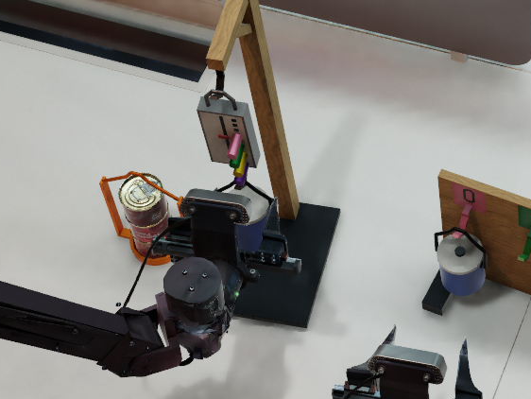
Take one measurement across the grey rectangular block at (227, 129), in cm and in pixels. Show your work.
Real size ≈ 5.7 cm
Edge pixels: (204, 136), (253, 123)
Size in the image = √((253 − 204)² + (136 − 123)²) = 51 px
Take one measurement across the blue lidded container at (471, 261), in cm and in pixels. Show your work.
Real size ≈ 5.6 cm
Edge pixels: (439, 265), (486, 255)
Size in the image = √((486 − 439)² + (265 − 255)²) = 48 px
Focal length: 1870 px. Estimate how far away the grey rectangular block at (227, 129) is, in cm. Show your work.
Distance = focal length × real size ÷ size in the image = 1870 × 5.7 ÷ 51 = 209.0 cm
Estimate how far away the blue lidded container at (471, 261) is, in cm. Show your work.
Distance = focal length × real size ÷ size in the image = 1870 × 5.6 ÷ 48 = 218.2 cm
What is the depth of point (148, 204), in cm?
222.9
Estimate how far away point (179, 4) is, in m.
2.505
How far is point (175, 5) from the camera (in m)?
2.510
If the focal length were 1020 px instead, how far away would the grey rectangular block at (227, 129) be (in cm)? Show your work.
Distance = focal length × real size ÷ size in the image = 1020 × 5.7 ÷ 51 = 114.0 cm
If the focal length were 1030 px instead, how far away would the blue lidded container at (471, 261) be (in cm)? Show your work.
Distance = focal length × real size ÷ size in the image = 1030 × 5.6 ÷ 48 = 120.2 cm
